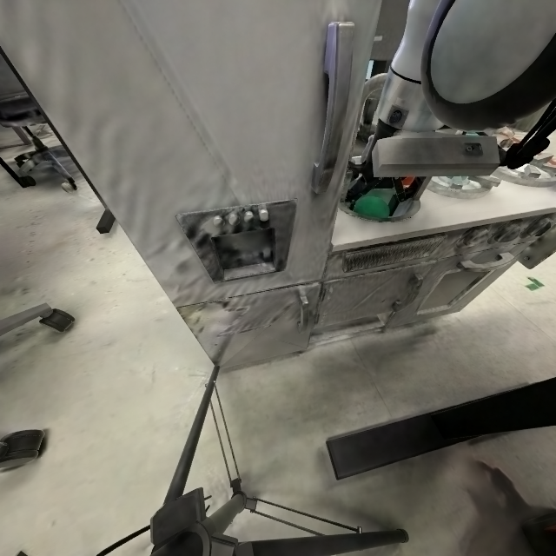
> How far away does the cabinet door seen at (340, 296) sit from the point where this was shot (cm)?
approximately 44.9cm
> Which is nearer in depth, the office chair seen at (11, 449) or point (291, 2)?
point (291, 2)
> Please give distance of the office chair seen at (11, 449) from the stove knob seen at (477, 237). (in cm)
approximately 106.1cm
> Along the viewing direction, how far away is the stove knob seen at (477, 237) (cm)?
approximately 39.3cm
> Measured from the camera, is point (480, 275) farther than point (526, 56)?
yes
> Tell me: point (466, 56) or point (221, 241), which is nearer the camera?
point (466, 56)
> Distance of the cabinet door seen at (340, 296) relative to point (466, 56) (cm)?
approximately 36.0cm
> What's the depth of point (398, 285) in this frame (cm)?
approximately 47.0cm
